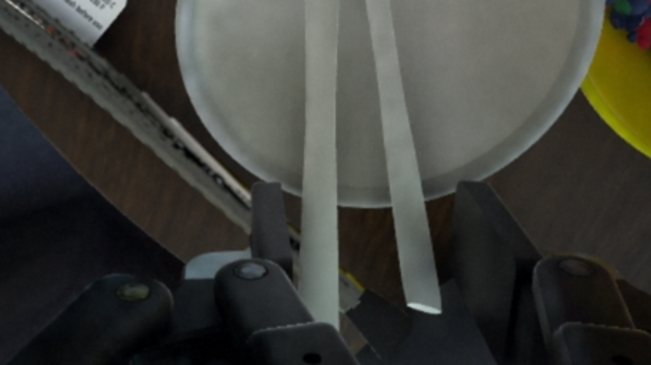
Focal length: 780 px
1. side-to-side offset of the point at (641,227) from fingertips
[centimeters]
right 14.2 centimeters
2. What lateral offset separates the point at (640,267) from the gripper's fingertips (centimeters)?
right 14.7 centimeters
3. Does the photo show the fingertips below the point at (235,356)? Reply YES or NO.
NO
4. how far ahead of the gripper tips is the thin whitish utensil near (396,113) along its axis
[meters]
0.020 meters
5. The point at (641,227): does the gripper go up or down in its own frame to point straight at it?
down
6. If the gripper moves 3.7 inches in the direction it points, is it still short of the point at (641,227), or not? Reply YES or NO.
YES
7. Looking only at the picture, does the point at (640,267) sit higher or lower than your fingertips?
lower
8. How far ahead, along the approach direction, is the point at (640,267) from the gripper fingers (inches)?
5.8 inches
